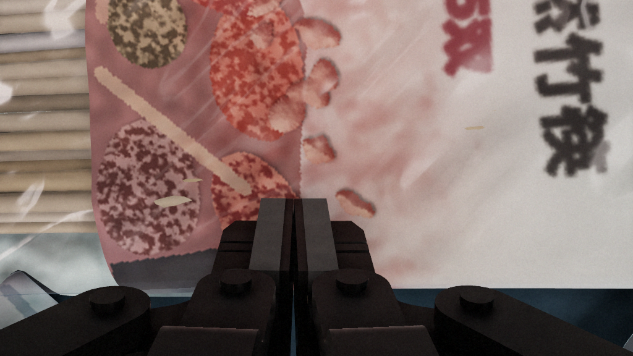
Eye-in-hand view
Depth-wise, the spot at pixel (414, 127) or the spot at pixel (442, 345): which comes first?
spot at pixel (442, 345)

Distance, the spot at pixel (414, 127) to the spot at pixel (559, 340)? I need it in inches. Just the number.
2.7

I want the depth gap: how far behind the spot at pixel (559, 340) is the spot at pixel (566, 187)? I need it in inches. Just the number.
2.2

How far away does the spot at pixel (191, 339) sit from the point where this was shot? I need it in inches. Just the number.
3.6

